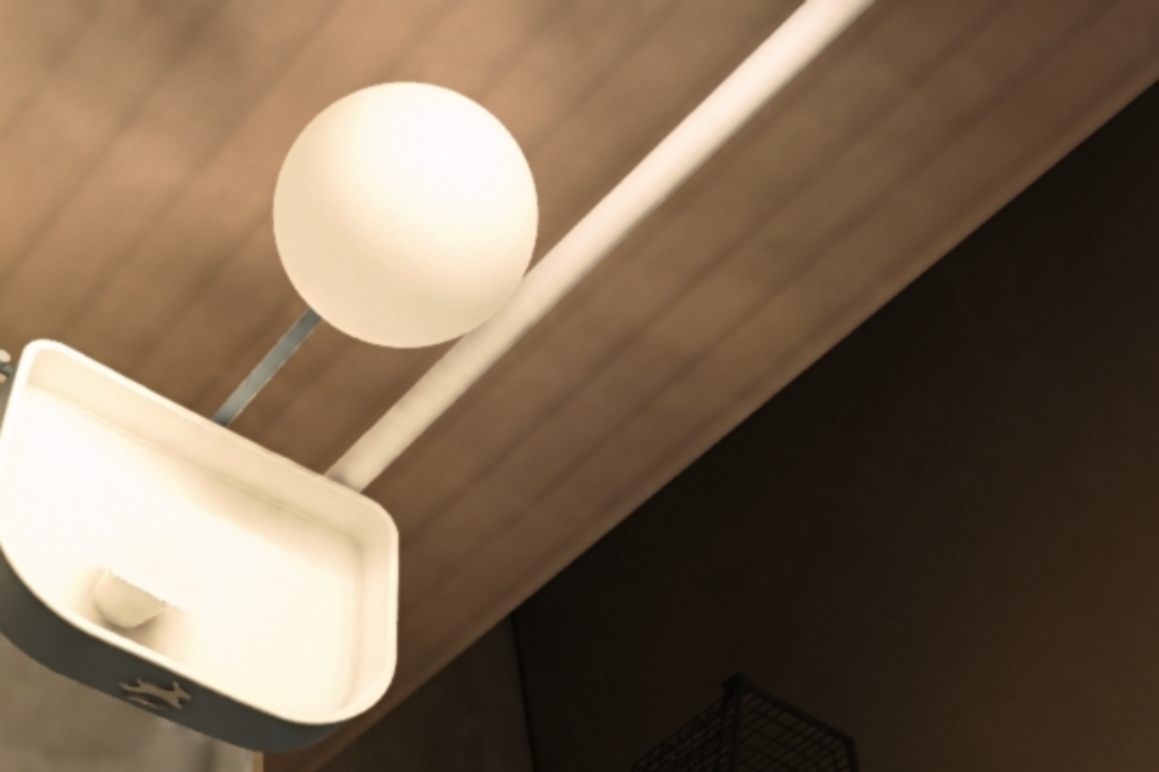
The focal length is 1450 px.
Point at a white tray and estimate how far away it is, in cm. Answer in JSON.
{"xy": [288, 587], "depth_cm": 117.5}
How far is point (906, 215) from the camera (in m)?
1.389
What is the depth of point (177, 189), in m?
1.285
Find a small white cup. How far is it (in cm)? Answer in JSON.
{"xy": [127, 594], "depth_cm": 99.8}
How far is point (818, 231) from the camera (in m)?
1.390
